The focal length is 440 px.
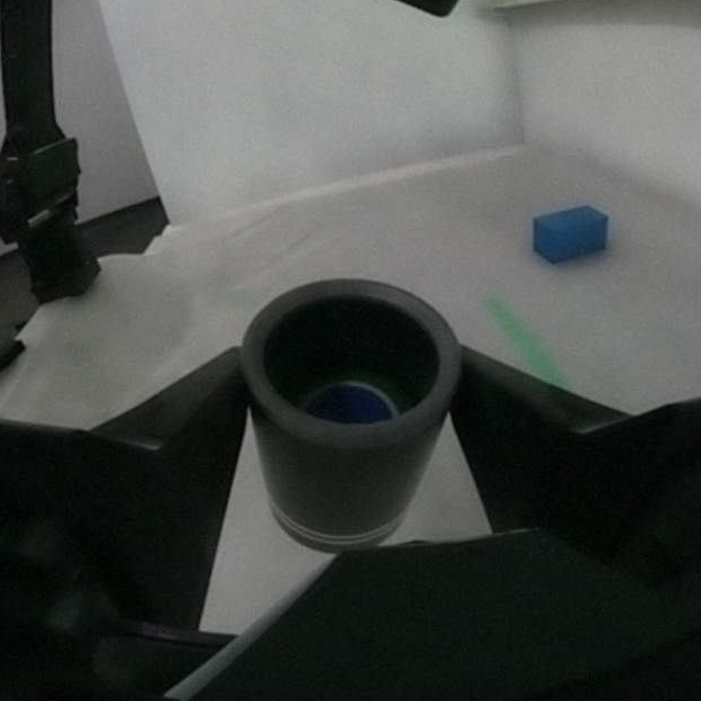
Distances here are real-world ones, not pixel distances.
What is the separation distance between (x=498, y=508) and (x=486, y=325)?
0.306 metres

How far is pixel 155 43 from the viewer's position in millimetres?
582

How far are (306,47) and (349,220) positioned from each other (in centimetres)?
35.7

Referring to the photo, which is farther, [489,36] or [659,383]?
[489,36]

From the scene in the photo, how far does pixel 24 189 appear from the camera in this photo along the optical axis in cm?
30.2

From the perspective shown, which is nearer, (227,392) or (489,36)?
(227,392)

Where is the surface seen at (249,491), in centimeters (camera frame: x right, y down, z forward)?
(-6.5, 9.5, 27.9)

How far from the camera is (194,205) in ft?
2.553

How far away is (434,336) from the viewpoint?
0.355ft

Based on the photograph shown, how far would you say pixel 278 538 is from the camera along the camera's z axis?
24.8 cm

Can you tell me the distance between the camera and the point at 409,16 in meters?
0.648

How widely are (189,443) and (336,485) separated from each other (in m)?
0.042

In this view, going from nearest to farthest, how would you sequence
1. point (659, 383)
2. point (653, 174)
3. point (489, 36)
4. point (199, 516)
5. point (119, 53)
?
point (199, 516), point (659, 383), point (653, 174), point (119, 53), point (489, 36)

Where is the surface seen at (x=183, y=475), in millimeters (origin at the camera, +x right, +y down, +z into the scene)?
(-26, 21, 65)

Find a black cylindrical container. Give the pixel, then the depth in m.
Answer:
[340,508], 0.108 m

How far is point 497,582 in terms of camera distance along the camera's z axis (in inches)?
1.03

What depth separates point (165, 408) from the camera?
0.070m

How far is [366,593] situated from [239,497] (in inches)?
10.79

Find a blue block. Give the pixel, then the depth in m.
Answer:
(555,228), 0.408 m
